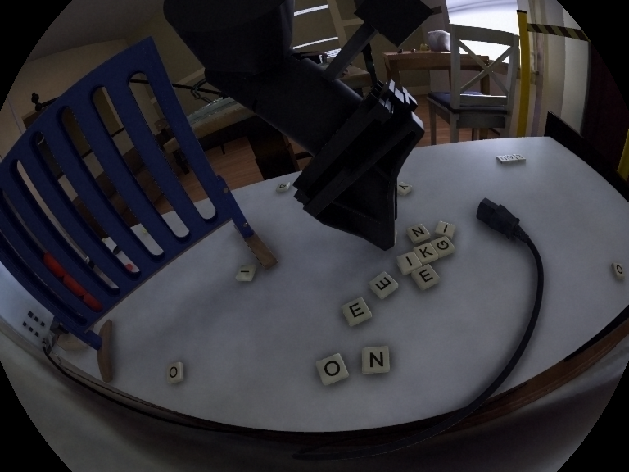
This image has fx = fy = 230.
- Work out whether the spot at (211, 129) or the spot at (486, 317) is the more distant one.
= spot at (211, 129)
- I need the depth offset of the spot at (324, 245) relative to the blue slatted rack at (108, 74), please. Give it in inches. Digits only.
= 5.5
- Estimate the distance from the camera to the black power cable at (508, 229). Give it in inches. Digits only.
= 6.7
- Next: the spot at (277, 241) or the spot at (286, 340), which is closer to the camera?
= spot at (286, 340)
- Compute the depth of the spot at (264, 255) in camera coordinates. Give it in inches. Digits only.
= 9.3
